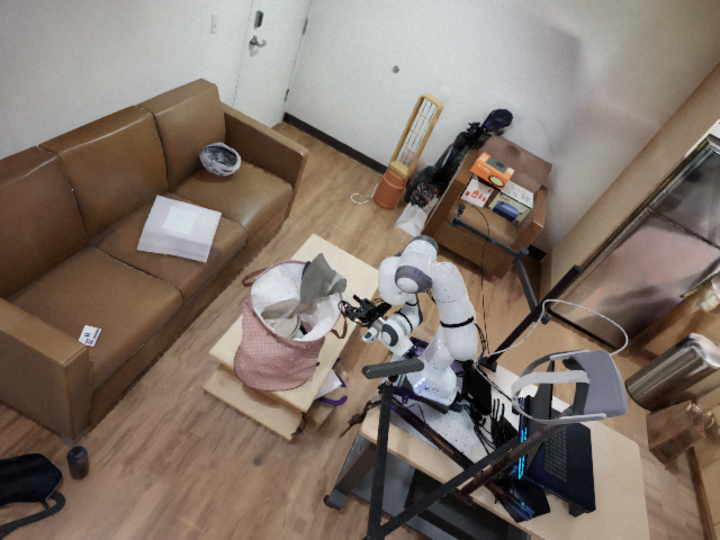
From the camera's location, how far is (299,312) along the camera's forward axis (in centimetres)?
219.7

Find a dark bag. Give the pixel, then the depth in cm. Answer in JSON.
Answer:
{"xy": [24, 470], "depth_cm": 179.9}

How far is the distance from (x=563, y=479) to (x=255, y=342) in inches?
50.11

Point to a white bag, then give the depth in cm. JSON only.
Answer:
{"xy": [413, 199], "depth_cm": 380.1}

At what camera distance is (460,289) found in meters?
1.499

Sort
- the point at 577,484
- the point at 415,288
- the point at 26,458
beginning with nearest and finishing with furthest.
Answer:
the point at 415,288
the point at 577,484
the point at 26,458

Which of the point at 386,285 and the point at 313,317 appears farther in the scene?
the point at 313,317

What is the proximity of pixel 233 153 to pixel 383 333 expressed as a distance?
1.681 metres

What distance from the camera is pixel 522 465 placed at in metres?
1.696

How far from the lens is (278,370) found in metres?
1.915

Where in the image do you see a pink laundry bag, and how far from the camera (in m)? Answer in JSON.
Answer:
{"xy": [270, 372], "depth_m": 1.920}

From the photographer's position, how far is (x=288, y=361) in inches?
72.90

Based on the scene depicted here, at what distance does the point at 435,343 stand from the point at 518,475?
570 mm

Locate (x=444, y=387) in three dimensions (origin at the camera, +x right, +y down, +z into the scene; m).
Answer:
(0.330, 0.456, 1.797)

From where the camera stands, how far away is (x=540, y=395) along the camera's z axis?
1.818 meters

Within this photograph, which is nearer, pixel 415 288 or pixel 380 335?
pixel 415 288

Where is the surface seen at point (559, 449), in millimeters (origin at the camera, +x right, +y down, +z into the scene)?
(777, 698, 1801)

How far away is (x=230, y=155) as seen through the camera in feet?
9.548

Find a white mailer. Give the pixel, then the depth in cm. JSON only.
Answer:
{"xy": [185, 240], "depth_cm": 237.1}

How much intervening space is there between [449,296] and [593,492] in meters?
0.961

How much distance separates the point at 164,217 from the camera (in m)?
2.466
